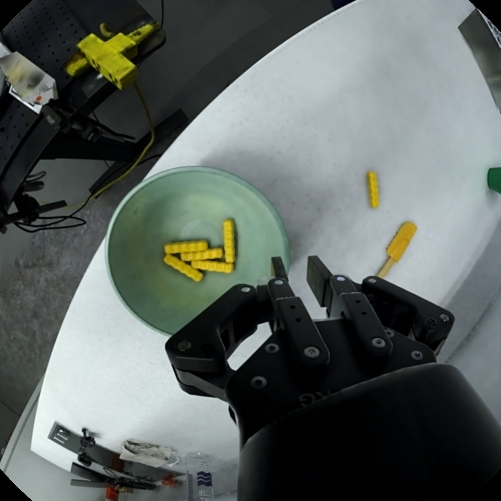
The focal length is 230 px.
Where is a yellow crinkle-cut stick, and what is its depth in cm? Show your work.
Pixel: (194, 273)
Edges: (165, 256), (201, 278)
Span in the image = √((201 − 165)² + (278 − 256)²) = 42 px
Real span ≈ 4.9 cm
Distance from the camera = focal length × real span ÷ span in the image = 230 × 4.9 ÷ 42 = 26.8 cm
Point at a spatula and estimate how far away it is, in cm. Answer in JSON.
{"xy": [409, 231], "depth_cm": 30.7}
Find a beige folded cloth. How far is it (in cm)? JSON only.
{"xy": [151, 453], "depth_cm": 42.9}
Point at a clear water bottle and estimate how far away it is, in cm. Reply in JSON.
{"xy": [201, 471], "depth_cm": 39.6}
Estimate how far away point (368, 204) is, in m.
0.287
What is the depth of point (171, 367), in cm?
33.3
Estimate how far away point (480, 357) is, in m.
0.263
